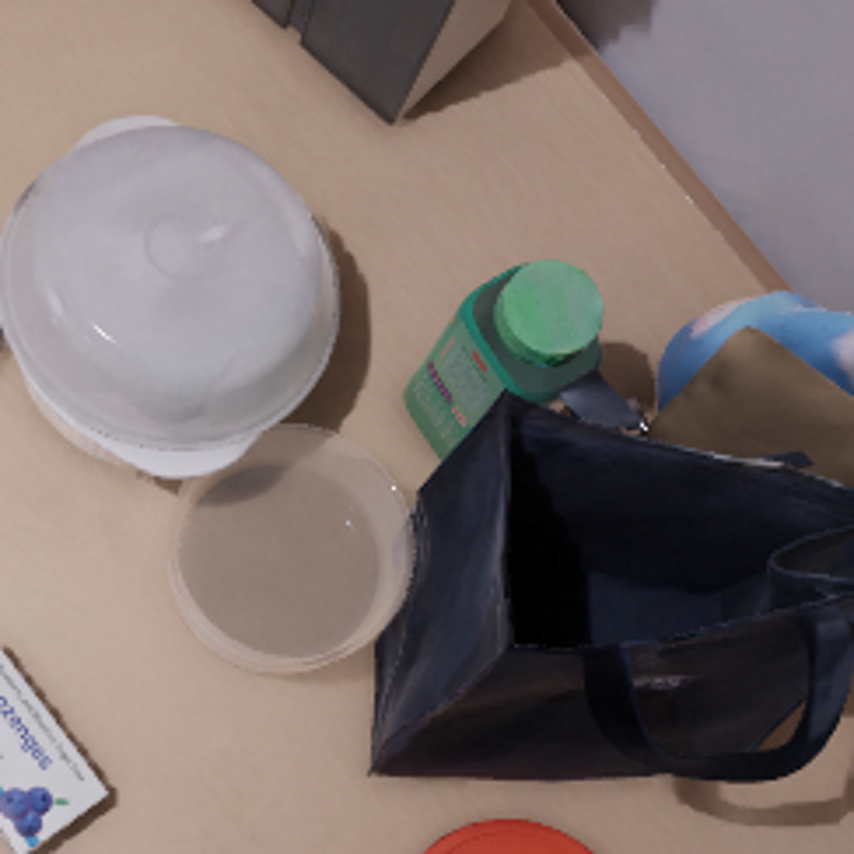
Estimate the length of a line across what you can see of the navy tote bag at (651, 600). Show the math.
True span ≈ 17.8 cm
Opposite edges: (645, 776), (658, 441)
Apparent span = √((658 - 645)² + (776 - 441)²) = 335 px
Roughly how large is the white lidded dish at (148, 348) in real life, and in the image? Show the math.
True span ≈ 20.2 cm
Opposite edges: (47, 168), (290, 410)
Apparent span = √((290 - 47)² + (410 - 168)²) = 343 px
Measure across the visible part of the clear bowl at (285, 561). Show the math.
True span ≈ 15.7 cm
Opposite edges: (182, 619), (398, 486)
Apparent span = √((398 - 182)² + (619 - 486)²) = 254 px
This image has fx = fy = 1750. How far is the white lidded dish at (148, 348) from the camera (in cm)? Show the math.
Distance = focal length × true span / apparent span = 1750 × 20.2 / 343 = 103.1 cm
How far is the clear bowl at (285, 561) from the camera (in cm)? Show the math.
Distance = focal length × true span / apparent span = 1750 × 15.7 / 254 = 108.2 cm
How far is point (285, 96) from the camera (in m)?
1.21
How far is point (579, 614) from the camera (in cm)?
114.3
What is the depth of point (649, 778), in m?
1.13
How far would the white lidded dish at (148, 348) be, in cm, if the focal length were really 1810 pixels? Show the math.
Distance = focal length × true span / apparent span = 1810 × 20.2 / 343 = 106.6 cm
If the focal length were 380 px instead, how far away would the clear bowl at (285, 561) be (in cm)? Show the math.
Distance = focal length × true span / apparent span = 380 × 15.7 / 254 = 23.5 cm
